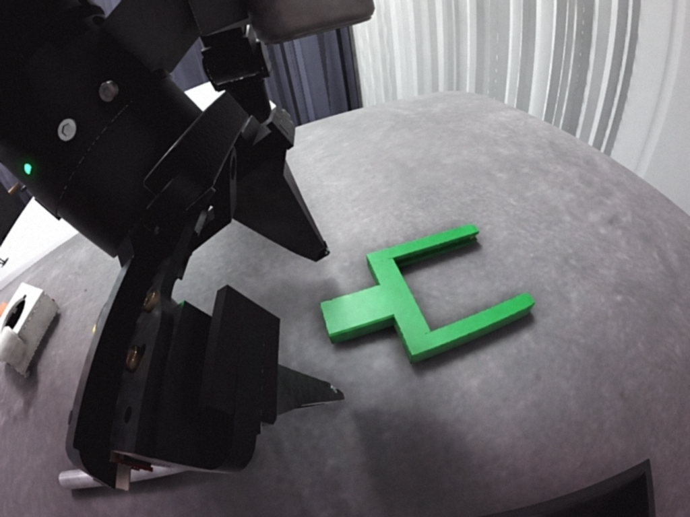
<question>Is the housing located at <27, 318> or the spot at pixel <431, 396> the nearer one?</question>
<answer>spot at pixel <431, 396></answer>
<question>How far into the scene is the spot at pixel <61, 280>, counting from the camera in cm? Round it.</question>
<answer>23</answer>
<question>How far apart are the housing located at <27, 318> and the holder located at <398, 311> in real space, point to point in cm? Round it.</question>
<answer>31</answer>
<question>Distance between the spot at pixel <431, 396> and the spot at pixel <229, 79> please
(in cm) Round it.</question>
<answer>41</answer>
<question>Which one is more distant from the lens: the spot at pixel <367, 375> or the spot at pixel <373, 476>?</question>
<answer>spot at pixel <367, 375></answer>
